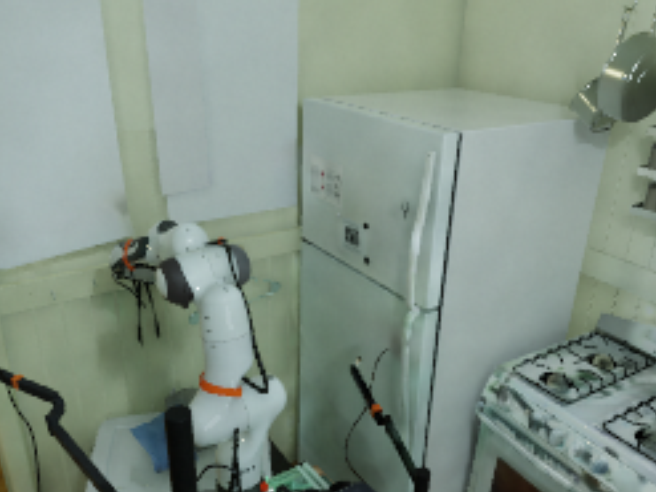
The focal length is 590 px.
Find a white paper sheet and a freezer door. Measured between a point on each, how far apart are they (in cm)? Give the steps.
White paper sheet: pixel (240, 11), depth ~ 189.2 cm
Freezer door: pixel (391, 176), depth ~ 174.4 cm
Difference in the image plane ~ 72.6 cm
Depth difference = 189.2 - 174.4 = 14.8 cm
Distance = sqrt(difference in the image plane**2 + depth difference**2) = sqrt(72.6**2 + 14.8**2) = 74.1 cm
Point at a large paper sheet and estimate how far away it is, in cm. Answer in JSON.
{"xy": [22, 94], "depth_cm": 161.8}
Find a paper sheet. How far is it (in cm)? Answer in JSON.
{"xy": [165, 11], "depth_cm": 176.2}
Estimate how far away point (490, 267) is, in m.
1.841
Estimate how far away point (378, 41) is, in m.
2.232
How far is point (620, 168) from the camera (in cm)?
201.0
